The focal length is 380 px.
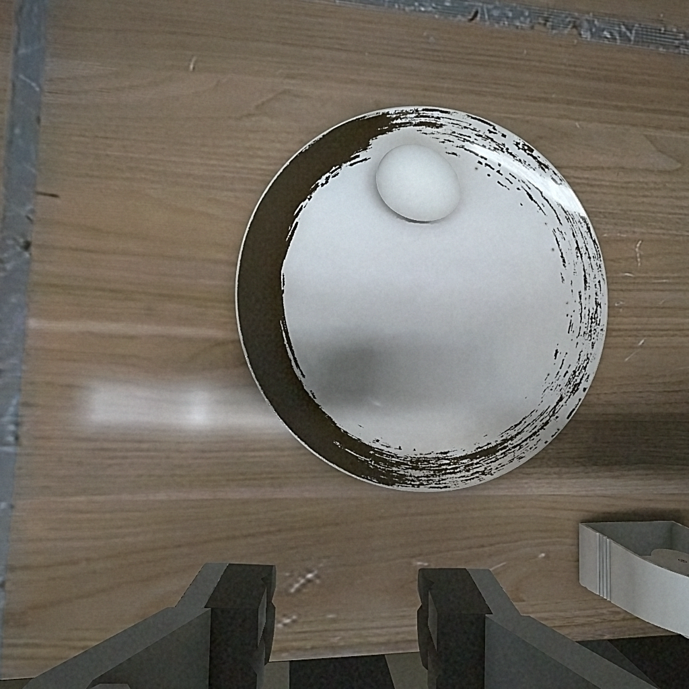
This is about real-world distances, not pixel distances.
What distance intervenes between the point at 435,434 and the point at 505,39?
11.79 inches

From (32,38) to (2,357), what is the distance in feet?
0.671

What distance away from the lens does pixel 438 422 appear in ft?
0.892

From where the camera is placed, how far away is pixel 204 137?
10.18 inches

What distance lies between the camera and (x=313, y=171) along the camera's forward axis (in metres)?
0.256

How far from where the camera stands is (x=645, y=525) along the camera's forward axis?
0.959 ft

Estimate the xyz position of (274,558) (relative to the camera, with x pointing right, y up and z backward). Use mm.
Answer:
(-47, -144, -258)

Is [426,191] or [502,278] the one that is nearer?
[426,191]

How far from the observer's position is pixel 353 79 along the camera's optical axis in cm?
27.3

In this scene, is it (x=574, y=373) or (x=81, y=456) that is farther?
(x=574, y=373)

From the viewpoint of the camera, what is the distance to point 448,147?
0.272m

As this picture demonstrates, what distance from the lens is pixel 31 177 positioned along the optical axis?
244 mm

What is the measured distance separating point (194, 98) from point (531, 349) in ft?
0.962

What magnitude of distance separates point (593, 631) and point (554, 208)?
315mm

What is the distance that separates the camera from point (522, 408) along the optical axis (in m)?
0.276

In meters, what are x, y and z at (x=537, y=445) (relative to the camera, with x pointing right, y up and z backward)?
(0.134, -0.070, -0.266)

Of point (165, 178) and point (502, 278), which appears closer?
point (165, 178)
